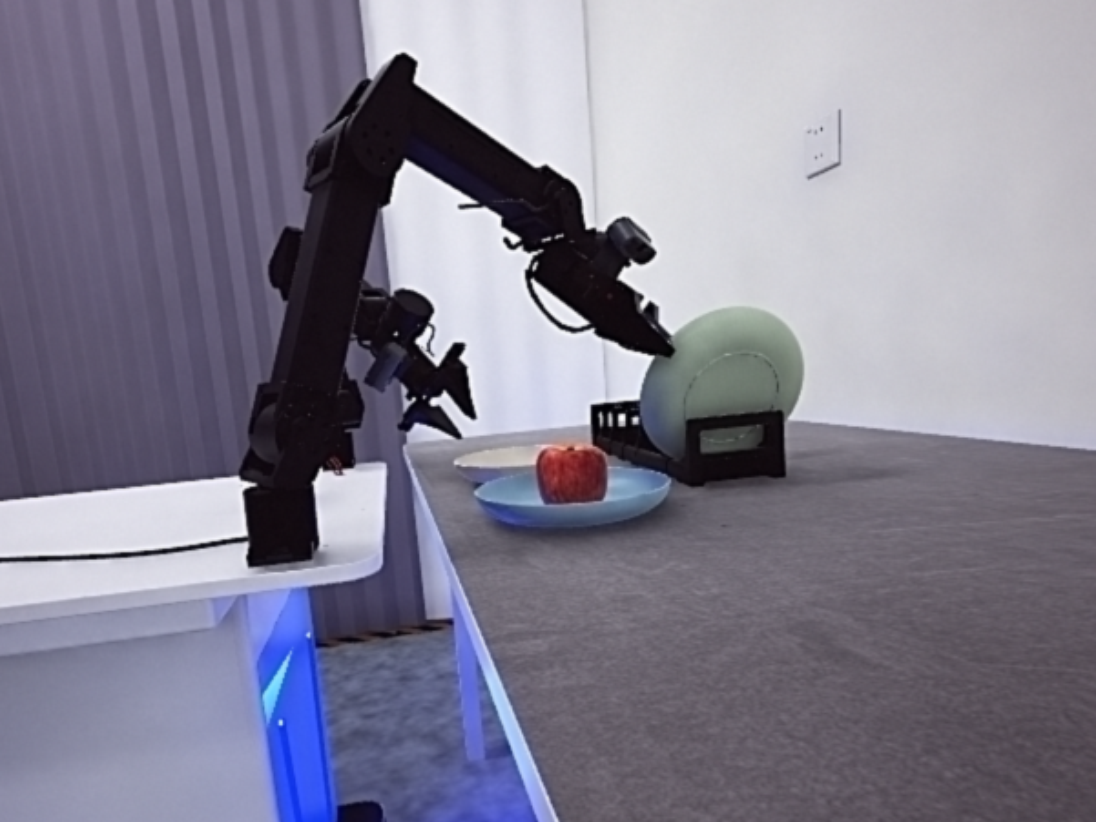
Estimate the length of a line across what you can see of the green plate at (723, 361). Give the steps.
Real span ≈ 18.7 cm
Opposite edges: (640, 405), (800, 347)
Span in the image = √((800 - 640)² + (405 - 347)²) = 170 px
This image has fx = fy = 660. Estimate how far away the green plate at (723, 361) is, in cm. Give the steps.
Depth = focal length · real span / span in the image = 660 · 18.7 / 170 = 72.6 cm
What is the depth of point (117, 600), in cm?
53.9
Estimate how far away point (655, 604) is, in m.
0.409
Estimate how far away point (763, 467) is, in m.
0.751
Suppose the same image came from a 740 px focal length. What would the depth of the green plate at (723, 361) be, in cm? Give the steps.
Depth = focal length · real span / span in the image = 740 · 18.7 / 170 = 81.4 cm
